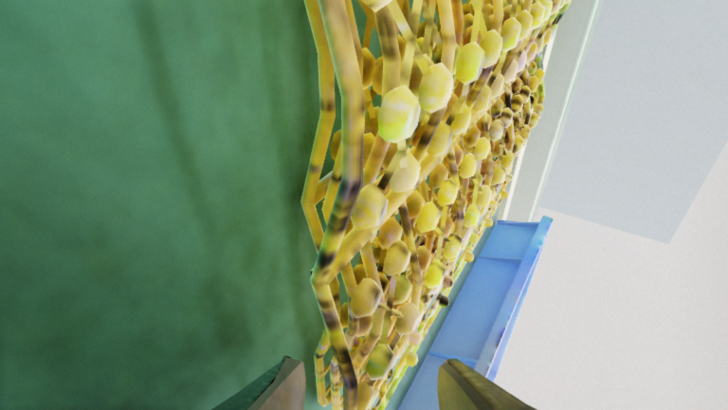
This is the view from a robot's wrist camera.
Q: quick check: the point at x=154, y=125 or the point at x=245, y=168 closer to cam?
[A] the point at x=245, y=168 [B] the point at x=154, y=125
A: B
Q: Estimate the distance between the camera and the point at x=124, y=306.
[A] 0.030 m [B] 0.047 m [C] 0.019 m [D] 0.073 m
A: D
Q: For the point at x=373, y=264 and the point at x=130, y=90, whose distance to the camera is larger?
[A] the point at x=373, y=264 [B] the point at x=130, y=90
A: A
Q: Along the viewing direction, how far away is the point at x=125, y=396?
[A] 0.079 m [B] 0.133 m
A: A
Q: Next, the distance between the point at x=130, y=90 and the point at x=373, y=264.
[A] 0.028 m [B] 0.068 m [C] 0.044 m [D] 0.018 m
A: B
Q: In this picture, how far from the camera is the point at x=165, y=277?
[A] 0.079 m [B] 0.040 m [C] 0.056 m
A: A
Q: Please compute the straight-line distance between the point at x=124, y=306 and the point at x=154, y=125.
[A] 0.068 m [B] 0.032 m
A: B
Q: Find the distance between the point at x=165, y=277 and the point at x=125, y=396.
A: 0.024 m.
